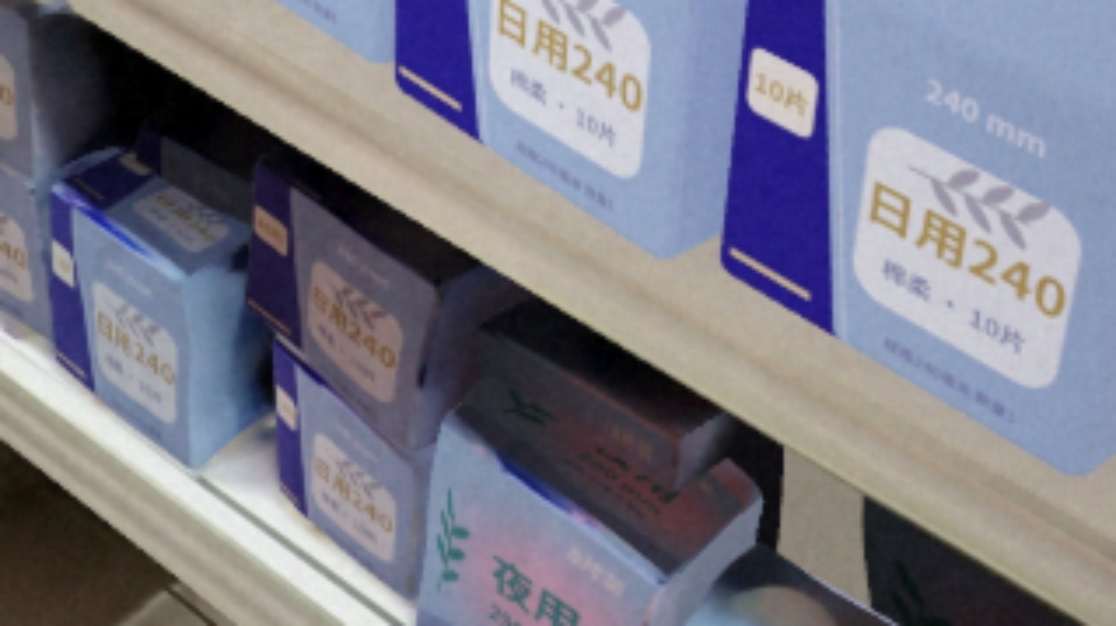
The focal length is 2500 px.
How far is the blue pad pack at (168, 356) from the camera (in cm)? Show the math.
Real span ≈ 17.0 cm
Edge pixels: (121, 154), (195, 472)
Span in the image = √((195 − 121)² + (472 − 154)²) = 326 px
Depth = focal length × real span ÷ span in the image = 2500 × 17.0 ÷ 326 = 130.4 cm
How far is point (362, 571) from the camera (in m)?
1.216
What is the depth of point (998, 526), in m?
0.888
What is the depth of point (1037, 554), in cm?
87.9
